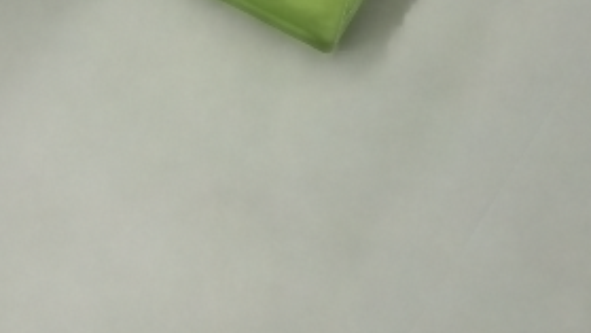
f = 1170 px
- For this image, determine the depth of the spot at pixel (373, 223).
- about 337 mm
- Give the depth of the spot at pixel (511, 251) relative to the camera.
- about 339 mm
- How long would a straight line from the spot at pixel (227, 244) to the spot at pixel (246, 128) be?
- about 37 mm
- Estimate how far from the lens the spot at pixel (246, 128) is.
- about 346 mm
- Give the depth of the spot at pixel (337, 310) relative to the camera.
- about 325 mm
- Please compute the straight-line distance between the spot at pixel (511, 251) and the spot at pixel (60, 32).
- about 148 mm
